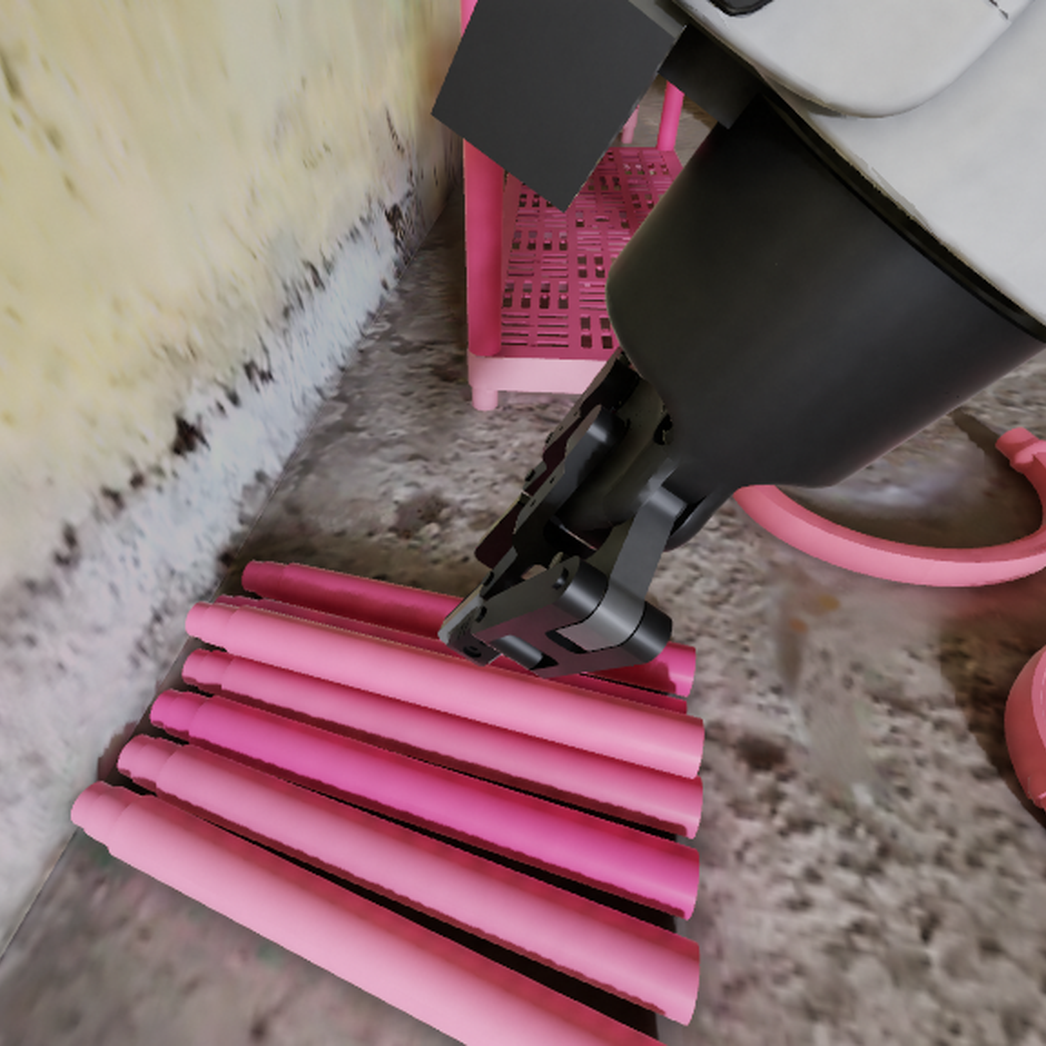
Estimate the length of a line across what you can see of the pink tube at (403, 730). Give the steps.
Actual size ≈ 24.3 cm
Edge pixels: (183, 673), (700, 808)
Size in the image = sqrt((700 - 183)^2 + (808 - 673)^2) = 534 px
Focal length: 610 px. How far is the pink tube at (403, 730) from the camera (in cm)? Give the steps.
Distance = focal length * actual size / size in the image = 610 * 24.3 / 534 = 27.8 cm
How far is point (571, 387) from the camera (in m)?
0.462
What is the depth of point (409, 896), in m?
0.230
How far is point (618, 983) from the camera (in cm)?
20.9
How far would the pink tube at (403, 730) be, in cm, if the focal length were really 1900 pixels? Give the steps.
Distance = focal length * actual size / size in the image = 1900 * 24.3 / 534 = 86.5 cm
